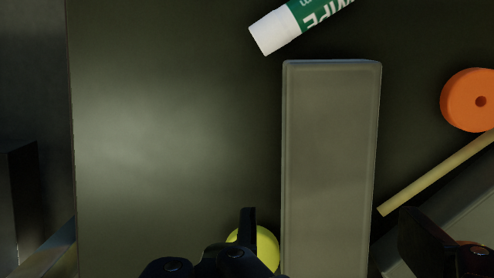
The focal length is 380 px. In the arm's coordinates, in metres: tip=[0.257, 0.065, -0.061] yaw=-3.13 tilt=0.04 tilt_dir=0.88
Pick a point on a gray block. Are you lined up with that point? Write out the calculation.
Gray block: pixel (325, 109)
Spot straight below the gripper: (314, 195)
Offset right in the image ≈ 0.004 m
Offset up in the image ≈ 0.045 m
Image right, in the arm's axes = (cos(yaw), sin(yaw)) = (cos(-3.13), sin(-3.13)) = (-1.000, -0.012)
Image up, in the arm's axes = (-sin(yaw), cos(yaw)) = (0.012, -1.000)
Move = offset right × image right + offset up × image up = 0.004 × (-1.000, -0.012) + 0.045 × (0.012, -1.000) = (-0.003, -0.045) m
Target = tip + move = (0.257, 0.065) + (-0.003, -0.045) = (0.254, 0.020) m
Length of the move = √((-0.003)² + (-0.045)²) = 0.045 m
Lined up (within 0.02 m)? 0.045 ≥ 0.02, so no
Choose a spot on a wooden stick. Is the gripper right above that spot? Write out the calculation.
Wooden stick: pixel (392, 204)
Spot straight below the gripper: (314, 195)
Offset right in the image ≈ 0.047 m
Offset up in the image ≈ -0.015 m
Image right, in the arm's axes = (cos(yaw), sin(yaw)) = (cos(-3.13), sin(-3.13)) = (-1.000, -0.012)
Image up, in the arm's axes = (-sin(yaw), cos(yaw)) = (0.012, -1.000)
Move = offset right × image right + offset up × image up = 0.047 × (-1.000, -0.012) + (-0.015) × (0.012, -1.000) = (-0.047, 0.014) m
Target = tip + move = (0.257, 0.065) + (-0.047, 0.014) = (0.210, 0.079) m
Length of the move = √((-0.047)² + 0.014²) = 0.049 m
Lined up (within 0.02 m)? 0.049 ≥ 0.02, so no
